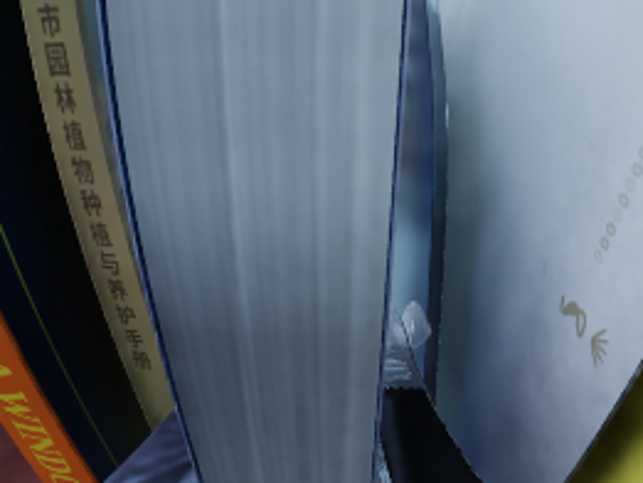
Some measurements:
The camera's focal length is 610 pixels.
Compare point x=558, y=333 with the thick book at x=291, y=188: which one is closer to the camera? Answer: the thick book at x=291, y=188
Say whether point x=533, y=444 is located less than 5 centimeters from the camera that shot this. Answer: no
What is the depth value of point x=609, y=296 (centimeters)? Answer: 8 centimeters
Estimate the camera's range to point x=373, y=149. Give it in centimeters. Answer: 3 centimeters
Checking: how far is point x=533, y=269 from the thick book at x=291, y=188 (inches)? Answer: 3 inches
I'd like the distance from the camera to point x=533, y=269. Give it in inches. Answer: 4 inches
